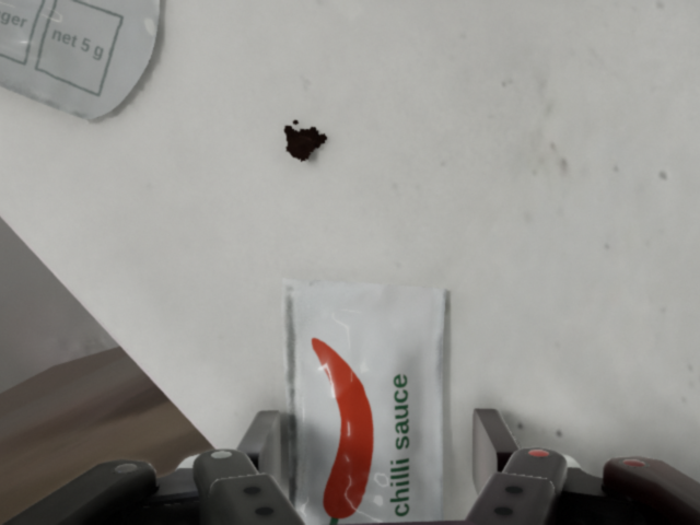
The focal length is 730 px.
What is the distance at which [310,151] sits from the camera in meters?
0.19

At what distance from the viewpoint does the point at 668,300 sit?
19.5 centimetres

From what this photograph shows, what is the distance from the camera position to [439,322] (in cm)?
19.5

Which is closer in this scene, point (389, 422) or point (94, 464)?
point (389, 422)

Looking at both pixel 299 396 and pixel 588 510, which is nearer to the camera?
pixel 588 510

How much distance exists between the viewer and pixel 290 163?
19.4 cm

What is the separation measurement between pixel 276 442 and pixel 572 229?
0.10 m

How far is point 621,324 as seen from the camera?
19.6 cm

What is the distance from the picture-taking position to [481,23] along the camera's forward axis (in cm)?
19.0

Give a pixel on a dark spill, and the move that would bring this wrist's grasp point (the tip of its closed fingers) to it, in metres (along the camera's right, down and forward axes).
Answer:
(310, 142), offset (-0.019, -0.082, -0.011)

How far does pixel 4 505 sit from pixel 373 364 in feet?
0.81

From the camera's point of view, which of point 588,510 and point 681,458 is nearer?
point 588,510

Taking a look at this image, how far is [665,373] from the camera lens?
0.645 ft

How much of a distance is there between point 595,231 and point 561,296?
0.065 feet

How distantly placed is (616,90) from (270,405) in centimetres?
12.6

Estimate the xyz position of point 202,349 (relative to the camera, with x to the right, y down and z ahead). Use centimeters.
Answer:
(-4.0, 2.4, 19.9)

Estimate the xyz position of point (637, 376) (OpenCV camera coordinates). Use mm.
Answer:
(79, 31, 197)

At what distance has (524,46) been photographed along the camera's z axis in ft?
0.62
